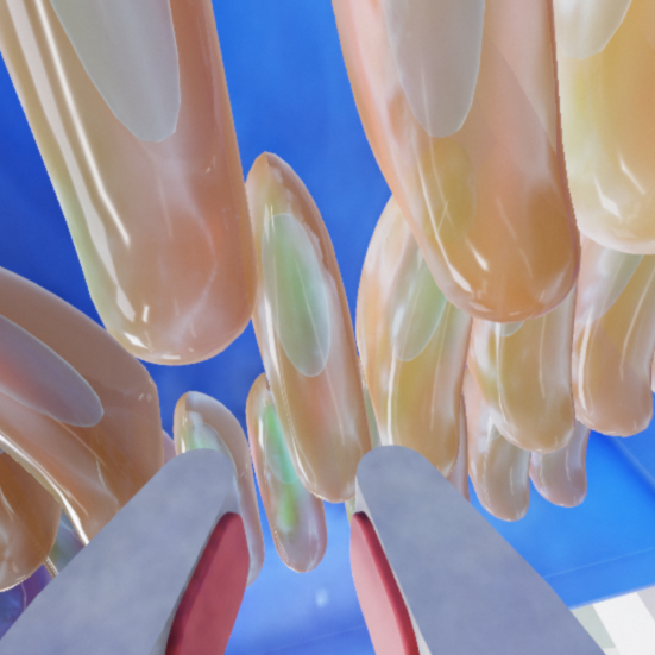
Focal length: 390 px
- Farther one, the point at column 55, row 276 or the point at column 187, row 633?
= point at column 55, row 276
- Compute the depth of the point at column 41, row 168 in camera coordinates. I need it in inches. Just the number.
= 3.2
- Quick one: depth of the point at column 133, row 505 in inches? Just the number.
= 3.4
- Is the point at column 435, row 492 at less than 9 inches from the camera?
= yes
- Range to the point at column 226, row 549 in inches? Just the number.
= 3.4
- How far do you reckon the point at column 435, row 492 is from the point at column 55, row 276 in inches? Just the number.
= 4.4
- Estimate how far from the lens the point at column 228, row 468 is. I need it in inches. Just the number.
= 3.8
